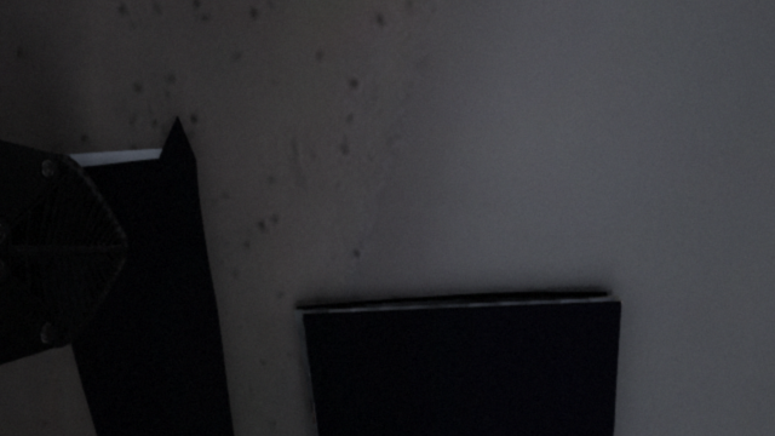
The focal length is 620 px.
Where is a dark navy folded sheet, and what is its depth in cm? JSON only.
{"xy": [435, 425], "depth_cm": 22.3}
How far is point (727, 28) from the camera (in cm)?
17.3
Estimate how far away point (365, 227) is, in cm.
20.7
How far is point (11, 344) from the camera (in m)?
0.132
